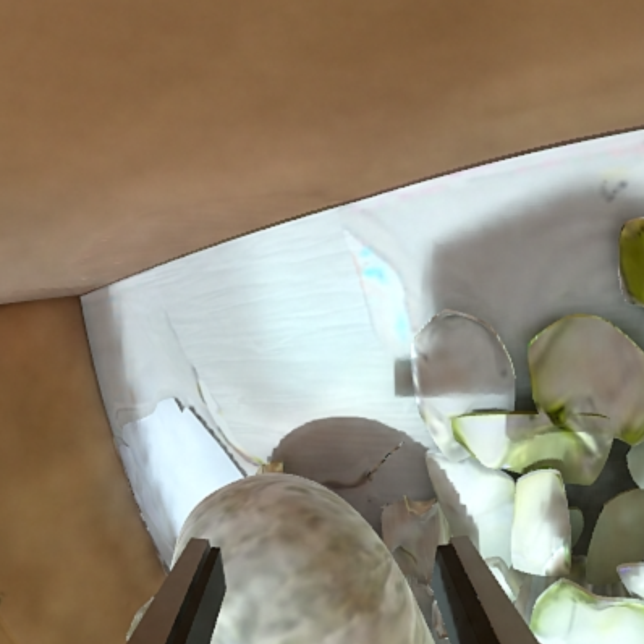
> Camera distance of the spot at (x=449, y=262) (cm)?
13.6 centimetres
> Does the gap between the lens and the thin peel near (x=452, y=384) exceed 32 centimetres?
No
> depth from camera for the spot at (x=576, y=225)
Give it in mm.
111 millimetres
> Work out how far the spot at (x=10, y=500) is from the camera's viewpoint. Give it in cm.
19.9 centimetres
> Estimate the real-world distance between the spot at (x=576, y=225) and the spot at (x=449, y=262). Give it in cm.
4.6 centimetres
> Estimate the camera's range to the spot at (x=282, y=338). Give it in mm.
179 millimetres
